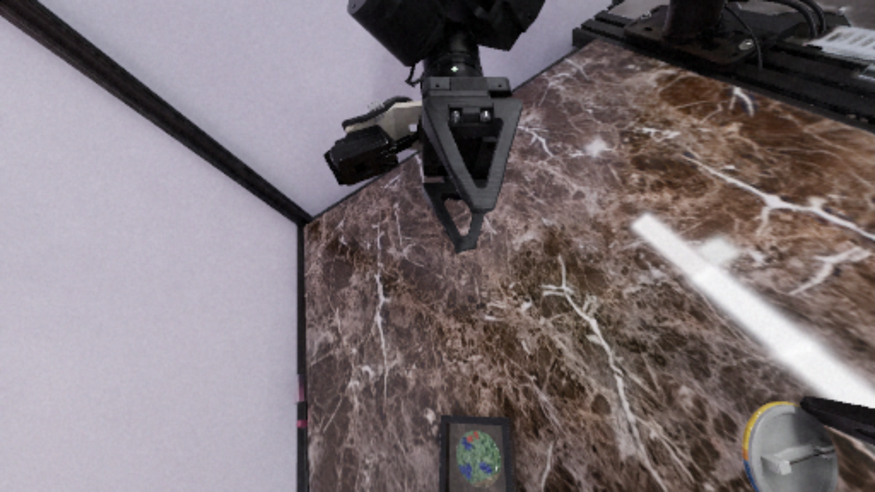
what depth is the black brooch case at
Report lengths in inches. Roughly is fine. Leave out the unit. -> 11
what depth is the brooch at (482, 455) at
Report lengths in inches. Roughly is fine. Leave out the unit. -> 10
what depth is the round badge at
Report lengths in inches. Roughly is fine. Leave out the unit. -> 5
Quick check: the brooch at (482, 455) wider than 0.8 inches? -> yes
